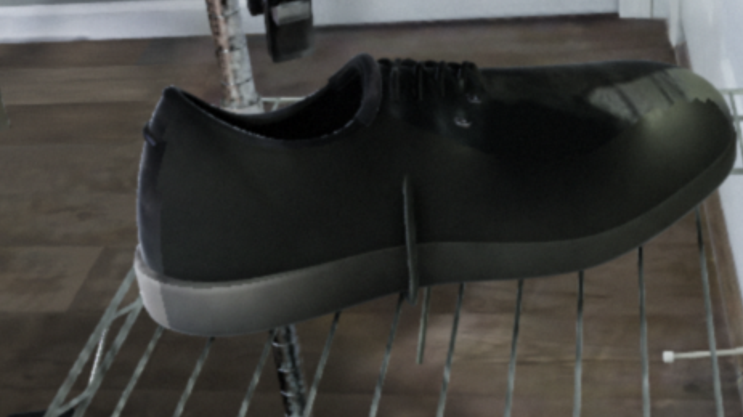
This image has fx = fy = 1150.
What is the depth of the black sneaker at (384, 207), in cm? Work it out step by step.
Actual size ≈ 27.7 cm
Edge pixels: (138, 202), (685, 215)
Size in pixels = √((685 − 138)² + (215 − 202)²) = 547 px
Distance = focal length × actual size ÷ size in pixels = 1150 × 27.7 ÷ 547 = 58.2 cm
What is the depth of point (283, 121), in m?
0.607
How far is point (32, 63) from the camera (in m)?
2.337
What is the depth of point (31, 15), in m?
2.402
